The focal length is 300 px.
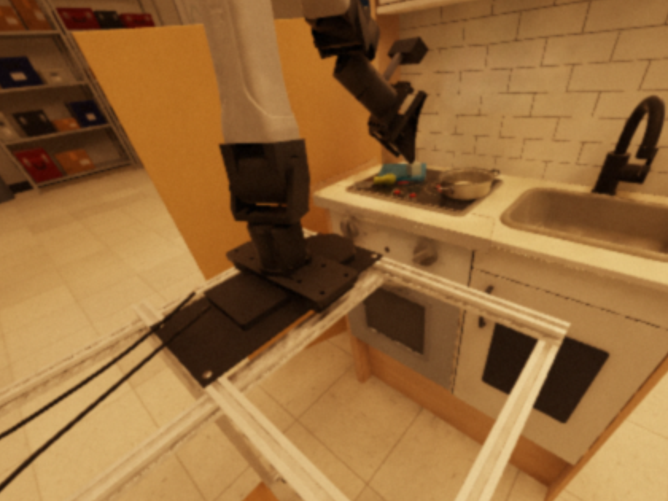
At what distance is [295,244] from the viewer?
1.212 feet

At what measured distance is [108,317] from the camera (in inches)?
63.94

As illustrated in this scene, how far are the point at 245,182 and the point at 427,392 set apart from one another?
774mm

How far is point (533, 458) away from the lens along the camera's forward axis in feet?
1.958

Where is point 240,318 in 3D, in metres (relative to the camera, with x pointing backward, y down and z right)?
(-0.344, 0.083, -0.099)

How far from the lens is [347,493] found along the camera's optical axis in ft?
2.284

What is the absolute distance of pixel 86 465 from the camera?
0.933 metres

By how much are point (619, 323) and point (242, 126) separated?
50.8 cm

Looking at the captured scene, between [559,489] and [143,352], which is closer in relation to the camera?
[559,489]

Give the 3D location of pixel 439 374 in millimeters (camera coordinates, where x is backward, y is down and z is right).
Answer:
(-641, 303, 261)

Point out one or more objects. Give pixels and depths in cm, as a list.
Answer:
- metal pot [471, 188]: 51.8 cm

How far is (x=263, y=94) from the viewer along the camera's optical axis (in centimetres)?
31.8

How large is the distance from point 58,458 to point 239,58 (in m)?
1.325

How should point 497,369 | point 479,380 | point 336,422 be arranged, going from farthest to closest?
point 336,422
point 479,380
point 497,369

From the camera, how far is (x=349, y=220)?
0.636 meters

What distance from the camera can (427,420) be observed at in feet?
2.692

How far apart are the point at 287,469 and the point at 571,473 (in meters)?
0.652

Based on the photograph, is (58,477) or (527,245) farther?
(58,477)
